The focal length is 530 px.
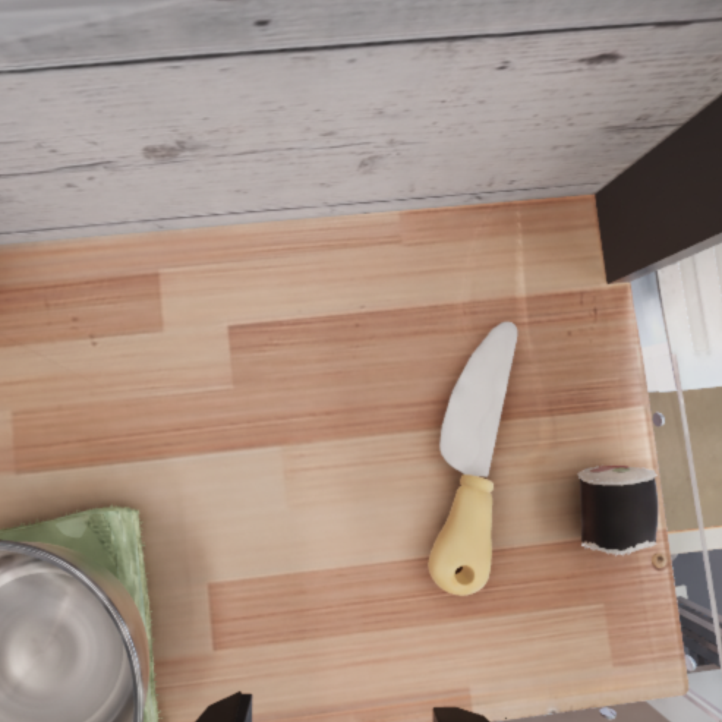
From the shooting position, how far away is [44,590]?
0.223 m

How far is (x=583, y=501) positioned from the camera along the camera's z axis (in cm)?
24.3

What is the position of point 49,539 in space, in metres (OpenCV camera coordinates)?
(-0.140, 0.081, 0.226)

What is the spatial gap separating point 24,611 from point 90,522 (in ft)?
0.157

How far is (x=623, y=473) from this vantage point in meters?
0.239

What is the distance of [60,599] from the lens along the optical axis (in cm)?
22.3

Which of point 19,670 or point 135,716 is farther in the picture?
point 19,670

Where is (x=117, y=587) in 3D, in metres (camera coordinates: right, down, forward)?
(-0.098, 0.092, 0.203)

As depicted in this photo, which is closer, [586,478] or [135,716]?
[135,716]

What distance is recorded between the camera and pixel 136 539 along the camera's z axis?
23.4cm

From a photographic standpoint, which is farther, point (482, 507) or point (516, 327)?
point (516, 327)

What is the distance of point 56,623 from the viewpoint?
0.222 metres

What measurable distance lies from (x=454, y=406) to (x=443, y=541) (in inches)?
2.43

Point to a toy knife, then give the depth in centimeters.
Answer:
[479, 393], 25.5 centimeters

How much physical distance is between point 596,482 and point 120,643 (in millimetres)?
222

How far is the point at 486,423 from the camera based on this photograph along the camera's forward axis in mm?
252

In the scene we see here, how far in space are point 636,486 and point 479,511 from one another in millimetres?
67

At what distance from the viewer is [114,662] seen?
0.729ft
